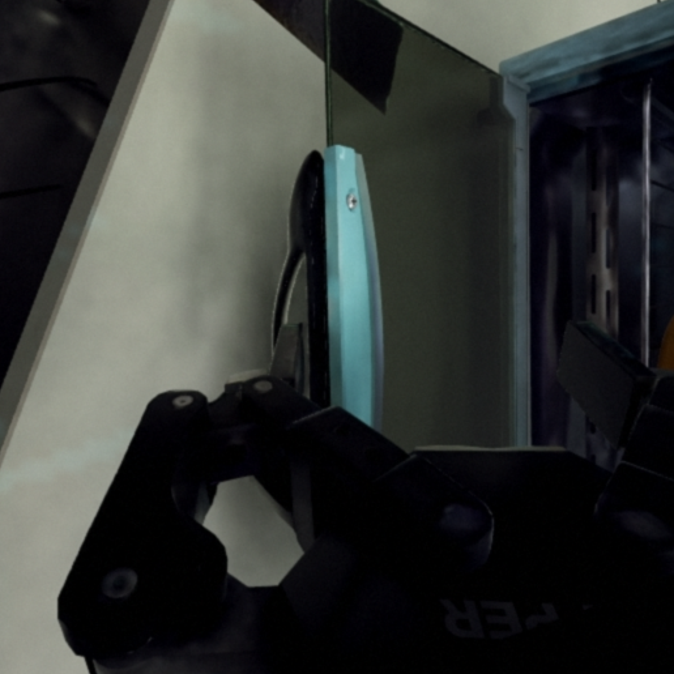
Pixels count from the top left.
Query: Left or right: which way must the jaws travel to line up with the spot at 310,214? Tell me briefly.
Result: left
Query: Need to align with the spot at 625,75: what's my horizontal and vertical correction? Tell me briefly.
Result: The offset is 10.4 centimetres right and 8.6 centimetres up.
Query: In this camera frame, is the spot at 310,214 above or below where the gripper is pointing, i.e. should it move up or down? Tell me briefly.
Result: Needs to go up.
